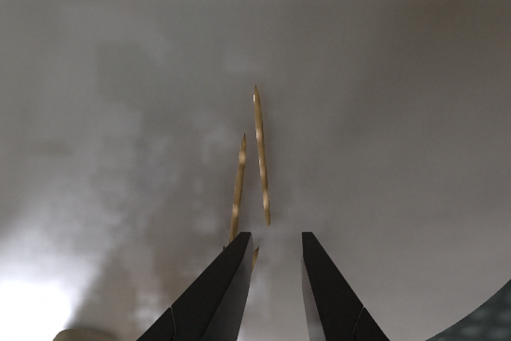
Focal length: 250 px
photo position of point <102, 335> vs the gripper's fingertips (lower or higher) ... Lower
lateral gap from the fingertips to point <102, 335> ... 12.5 cm to the left
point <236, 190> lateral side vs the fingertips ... Left
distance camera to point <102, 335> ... 17.3 cm
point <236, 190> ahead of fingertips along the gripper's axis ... 0.9 cm
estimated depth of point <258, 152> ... 8.5 cm
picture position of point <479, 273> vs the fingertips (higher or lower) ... Lower
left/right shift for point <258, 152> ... 0.6 cm to the left
